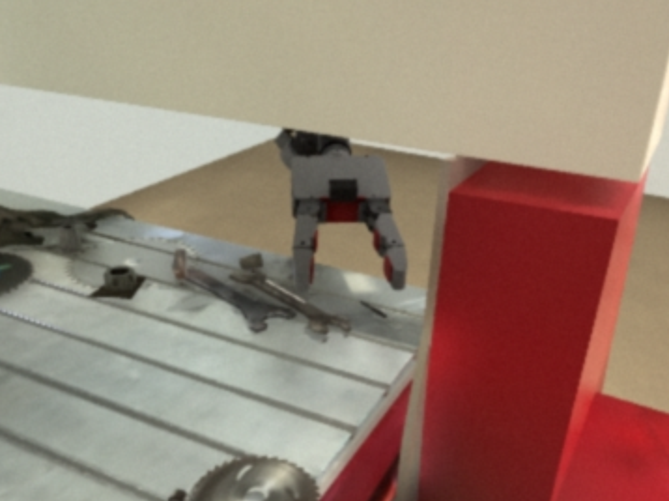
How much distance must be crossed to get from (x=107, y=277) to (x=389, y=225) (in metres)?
0.40

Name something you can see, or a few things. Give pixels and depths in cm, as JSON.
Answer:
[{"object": "open-end wrench", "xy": [264, 285], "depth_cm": 100.9}, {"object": "dark flat wrench", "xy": [199, 277], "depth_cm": 103.8}]

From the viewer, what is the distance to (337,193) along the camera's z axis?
1.01 m

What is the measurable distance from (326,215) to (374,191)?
7.9cm

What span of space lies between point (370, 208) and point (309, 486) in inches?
18.65

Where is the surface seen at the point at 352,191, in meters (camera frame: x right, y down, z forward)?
(0.025, -0.082, 1.011)

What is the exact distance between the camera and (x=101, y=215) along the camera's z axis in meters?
1.25

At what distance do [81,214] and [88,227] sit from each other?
2.68 inches

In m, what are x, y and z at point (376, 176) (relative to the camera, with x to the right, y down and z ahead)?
(0.063, -0.109, 1.073)

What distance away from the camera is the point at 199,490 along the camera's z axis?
2.065 feet

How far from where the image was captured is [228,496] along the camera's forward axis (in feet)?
2.05

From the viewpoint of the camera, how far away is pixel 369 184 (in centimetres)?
105.7

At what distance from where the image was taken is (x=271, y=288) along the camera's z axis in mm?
999

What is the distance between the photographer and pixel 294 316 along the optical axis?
94.3cm

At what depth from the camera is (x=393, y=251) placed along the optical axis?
943 millimetres
